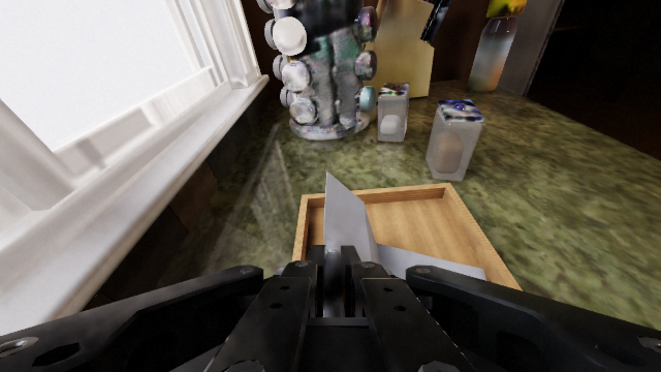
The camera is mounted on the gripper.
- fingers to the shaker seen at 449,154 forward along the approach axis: 158 mm
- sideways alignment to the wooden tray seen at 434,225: 111 mm to the right
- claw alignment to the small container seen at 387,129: 98 mm to the right and 149 mm up
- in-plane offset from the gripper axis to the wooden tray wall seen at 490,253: 136 mm to the right and 12 mm down
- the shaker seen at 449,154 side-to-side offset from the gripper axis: 149 mm to the right
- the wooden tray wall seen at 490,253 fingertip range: 153 mm
